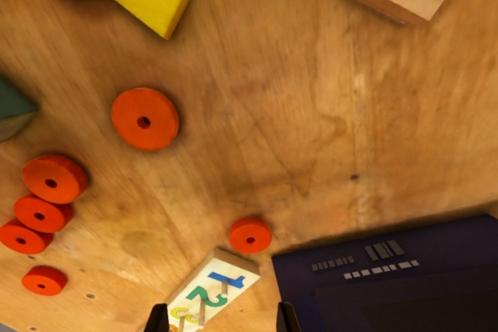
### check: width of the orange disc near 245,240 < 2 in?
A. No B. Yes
B.

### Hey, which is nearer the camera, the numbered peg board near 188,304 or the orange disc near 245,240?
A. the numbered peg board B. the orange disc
B.

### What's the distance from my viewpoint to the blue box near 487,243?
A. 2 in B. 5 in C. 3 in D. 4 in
B.

